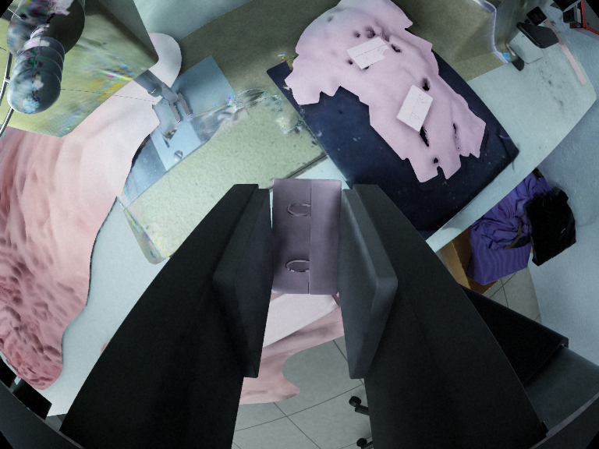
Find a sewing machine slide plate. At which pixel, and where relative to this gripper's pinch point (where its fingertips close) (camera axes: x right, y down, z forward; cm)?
[147, 173], offset (-13.1, -4.6, 11.5)

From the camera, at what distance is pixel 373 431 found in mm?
31

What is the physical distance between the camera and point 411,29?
0.171 m

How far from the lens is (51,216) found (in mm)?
159

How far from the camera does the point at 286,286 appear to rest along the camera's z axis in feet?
0.236

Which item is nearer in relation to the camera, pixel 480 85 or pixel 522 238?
pixel 480 85

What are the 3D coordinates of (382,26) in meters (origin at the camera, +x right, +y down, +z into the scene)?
(0.072, -0.171, 0.161)

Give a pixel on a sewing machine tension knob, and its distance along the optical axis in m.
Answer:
(47, 100), 0.029 m

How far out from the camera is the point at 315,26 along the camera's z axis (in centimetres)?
16.7

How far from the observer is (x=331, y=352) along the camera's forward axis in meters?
0.968

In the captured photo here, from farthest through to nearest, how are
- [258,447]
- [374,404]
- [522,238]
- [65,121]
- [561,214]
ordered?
[258,447], [522,238], [561,214], [65,121], [374,404]

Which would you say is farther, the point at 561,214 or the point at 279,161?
the point at 561,214

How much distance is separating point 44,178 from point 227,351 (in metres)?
0.282

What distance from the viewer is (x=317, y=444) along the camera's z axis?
3.287ft

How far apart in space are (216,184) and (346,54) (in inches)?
5.64

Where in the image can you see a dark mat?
[429,206]

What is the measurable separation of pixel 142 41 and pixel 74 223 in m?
0.199

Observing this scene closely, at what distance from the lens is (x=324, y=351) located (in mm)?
969

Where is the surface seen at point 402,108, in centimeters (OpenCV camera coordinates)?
(7.4, -8.3, 15.7)

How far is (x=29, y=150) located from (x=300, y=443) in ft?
5.160
